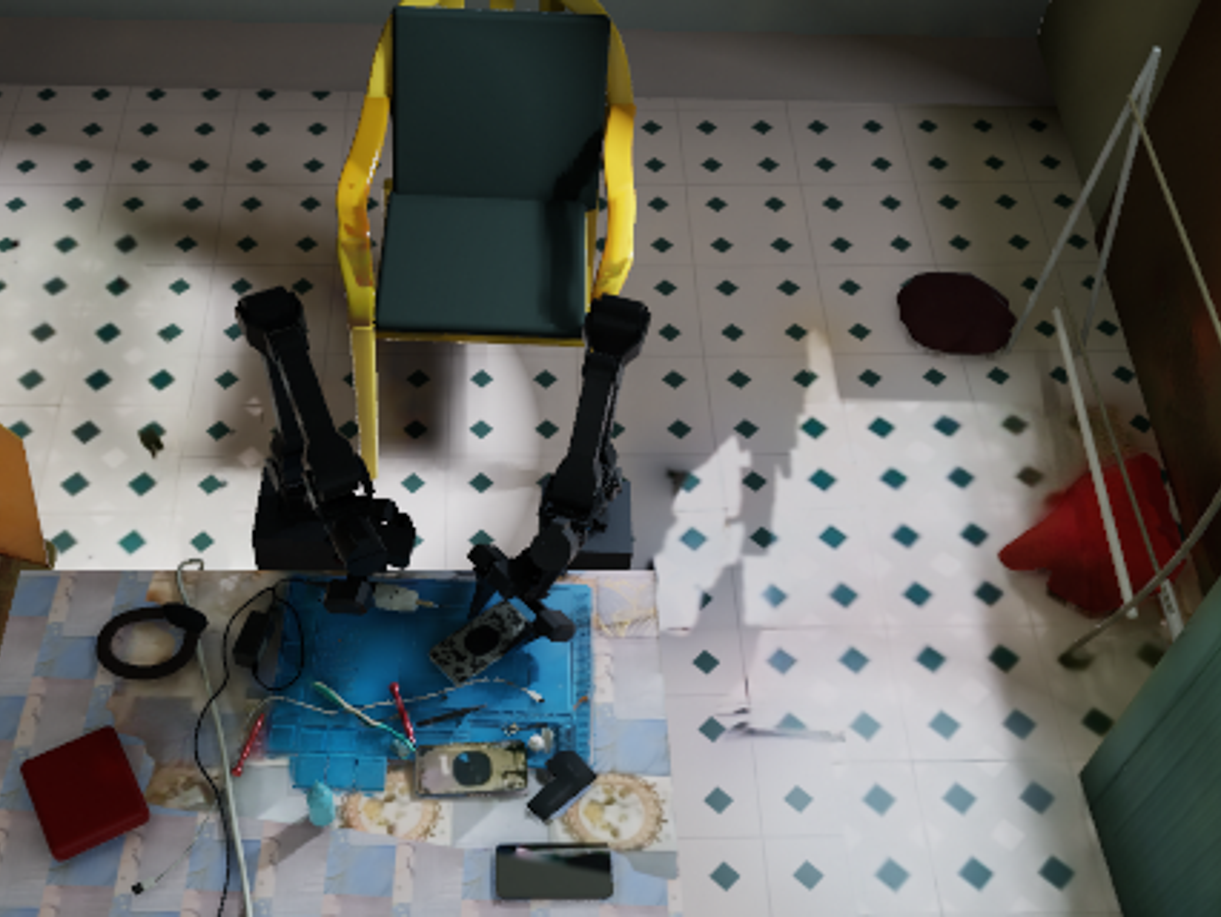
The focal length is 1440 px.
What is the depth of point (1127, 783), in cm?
254.8
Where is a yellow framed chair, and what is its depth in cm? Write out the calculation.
Location: (488, 230)
Endpoints: (336, 240), (633, 240)
Size in the image = 633 − 336 = 297 px
Real size ≈ 56.6 cm
Distance from the camera = focal length × real size / size in the image = 1440 × 56.6 / 297 = 274.4 cm
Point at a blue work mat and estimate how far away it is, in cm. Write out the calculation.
Location: (376, 649)
Endpoints: (275, 680), (589, 691)
Size in the image = √((589 − 275)² + (691 − 680)²) = 314 px
Real size ≈ 44.2 cm
Distance from the camera = focal length × real size / size in the image = 1440 × 44.2 / 314 = 202.7 cm
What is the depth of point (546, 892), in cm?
183.4
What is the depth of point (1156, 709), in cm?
244.1
